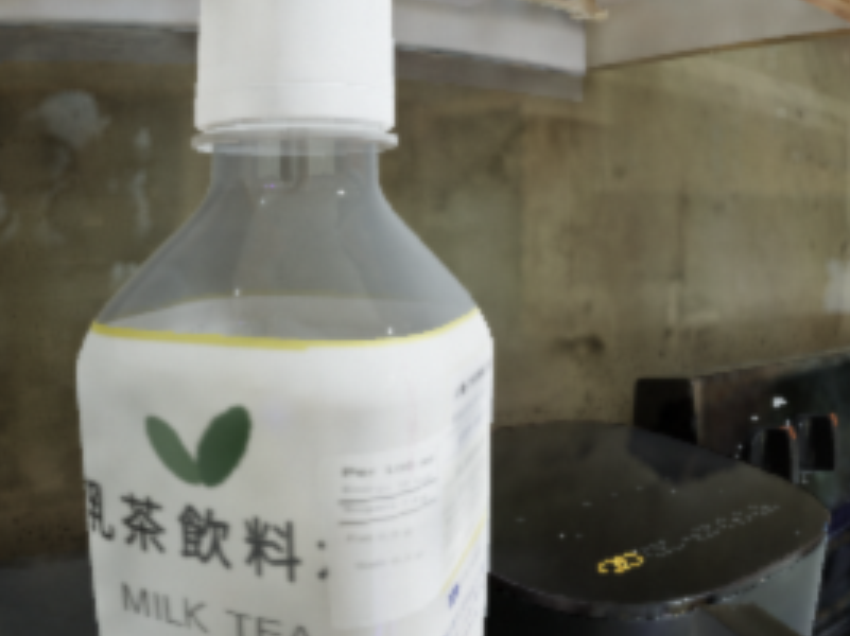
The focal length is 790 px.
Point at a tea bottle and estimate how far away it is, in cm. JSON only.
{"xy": [272, 395], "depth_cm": 9.6}
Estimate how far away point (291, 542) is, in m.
0.099
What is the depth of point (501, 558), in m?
0.374
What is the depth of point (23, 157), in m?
0.423
